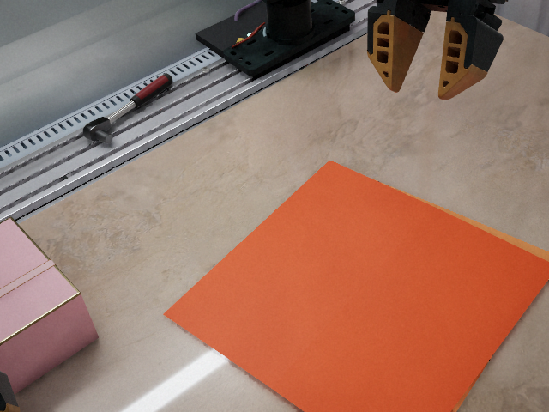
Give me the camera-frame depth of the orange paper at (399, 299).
~716 millimetres
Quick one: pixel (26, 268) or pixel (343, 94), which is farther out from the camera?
pixel (343, 94)
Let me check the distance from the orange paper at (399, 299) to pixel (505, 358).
~111 millimetres
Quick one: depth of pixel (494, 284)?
~721 millimetres
